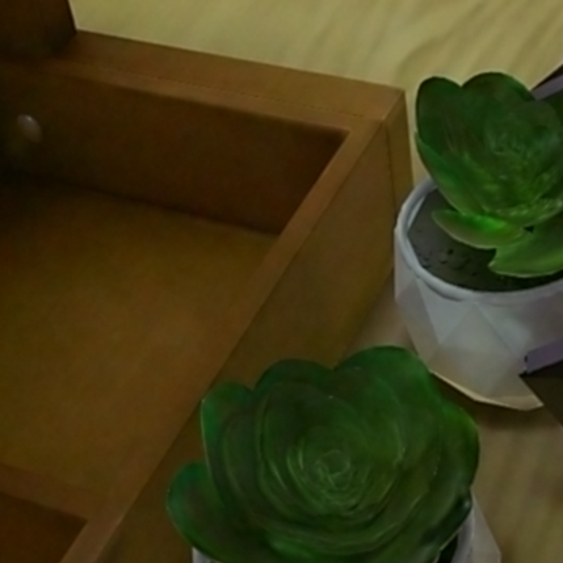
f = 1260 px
Prompt: Is the spot at (146, 399) further back in the scene than the green succulent at (513, 163)?
Response: Yep.

Prompt: Say the depth of the spot at (185, 32). Give it in millimeters.
Response: 478

Prompt: Depth reading at the spot at (517, 159)? Give it in millimeters.
Response: 290

Prompt: Tell me the distance from the viewpoint to the spot at (461, 235). Give it in millimeters.
Response: 281

Prompt: Need the farther of the spot at (520, 267) and the spot at (365, 109) from the camera.
Response: spot at (365, 109)

Prompt: Camera distance of the spot at (512, 104)? Give it in millimeters.
Response: 310

